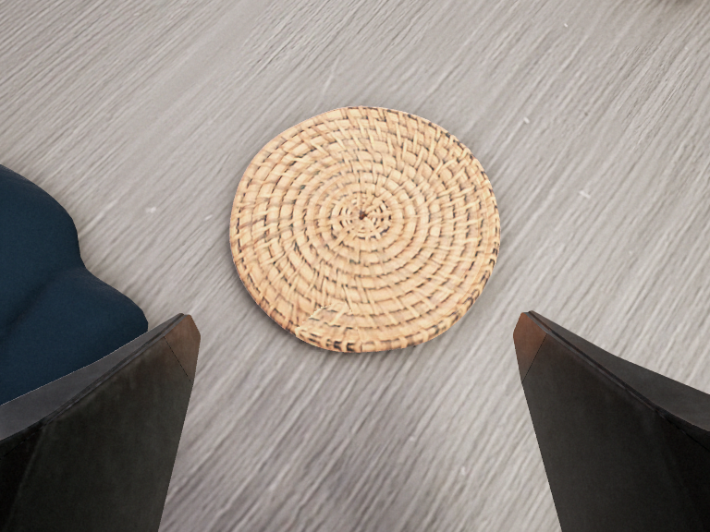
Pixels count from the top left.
What's the distance from my viewpoint to the spot at pixel (27, 171)? Answer in a sentence.
I'd say 232 mm.
the depth at the spot at pixel (187, 297)? Answer in a sentence.
It's 211 mm away.
What distance is the spot at pixel (309, 246) from the camera at? Tell me briefly.
Roughly 211 mm.
Any idea how far the spot at pixel (337, 4) is from the spot at pixel (187, 297)? Tell me briefly.
Just about 156 mm.
